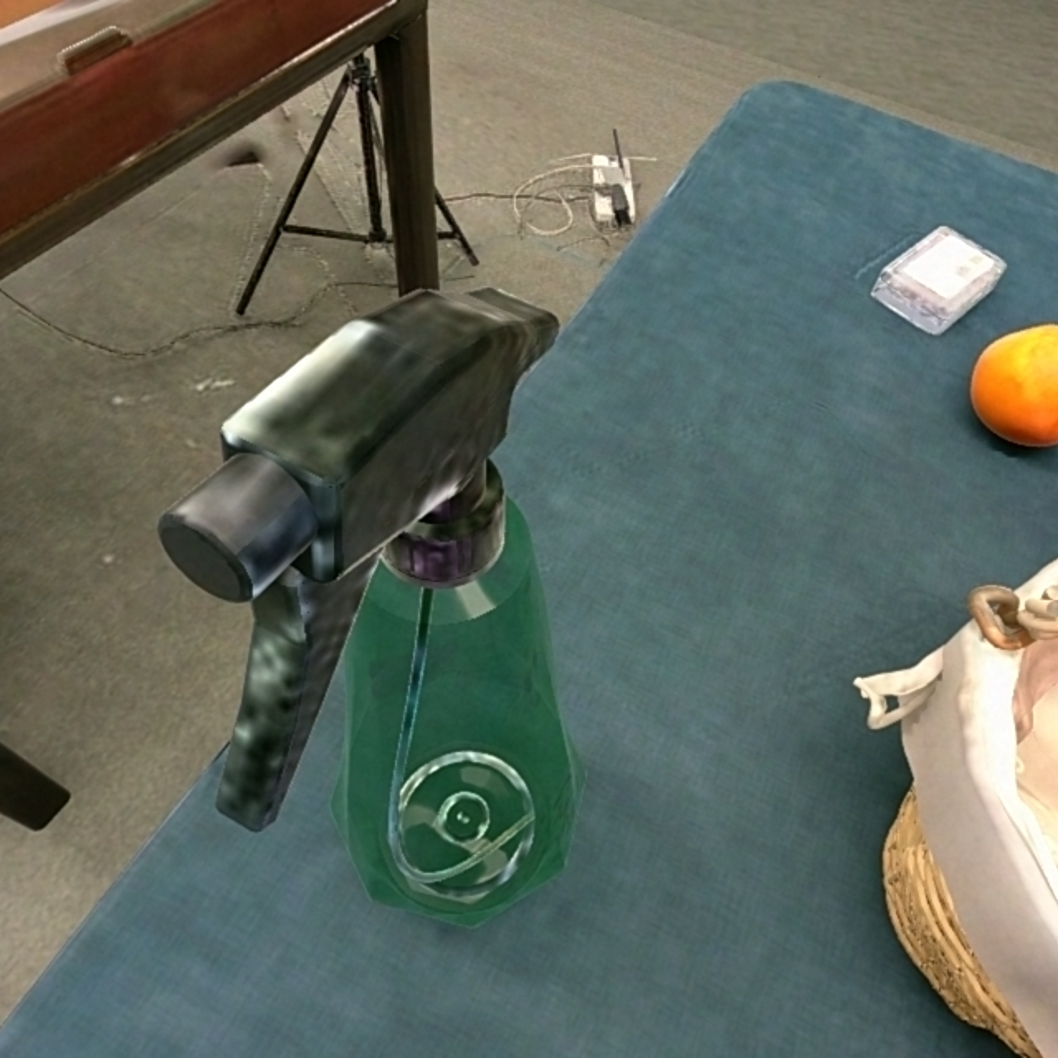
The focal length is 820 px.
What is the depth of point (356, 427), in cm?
11.0
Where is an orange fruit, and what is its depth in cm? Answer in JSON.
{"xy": [1057, 371], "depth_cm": 48.7}
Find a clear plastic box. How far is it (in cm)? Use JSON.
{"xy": [915, 280], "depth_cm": 59.1}
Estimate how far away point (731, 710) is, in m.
0.415
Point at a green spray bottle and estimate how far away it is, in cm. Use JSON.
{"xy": [495, 799], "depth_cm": 23.8}
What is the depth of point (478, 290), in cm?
15.7
